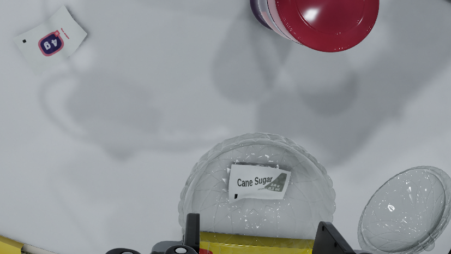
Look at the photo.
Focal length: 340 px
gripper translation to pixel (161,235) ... 3 in left, 3 in down and 6 in forward.
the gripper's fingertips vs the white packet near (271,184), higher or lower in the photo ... Lower.
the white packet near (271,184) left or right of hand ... Right.
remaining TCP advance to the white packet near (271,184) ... 5 in.
